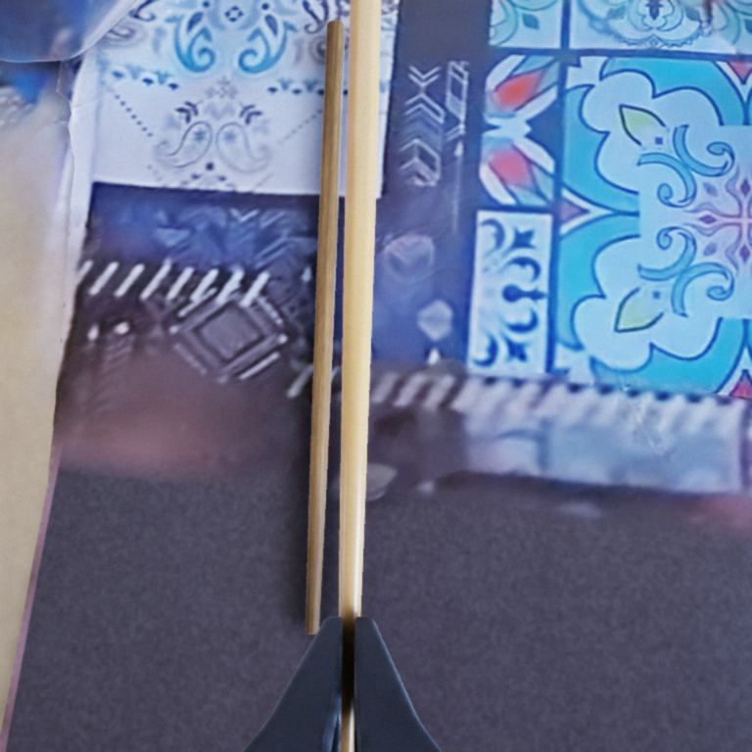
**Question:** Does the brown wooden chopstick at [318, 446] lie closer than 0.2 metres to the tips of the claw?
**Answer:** Yes.

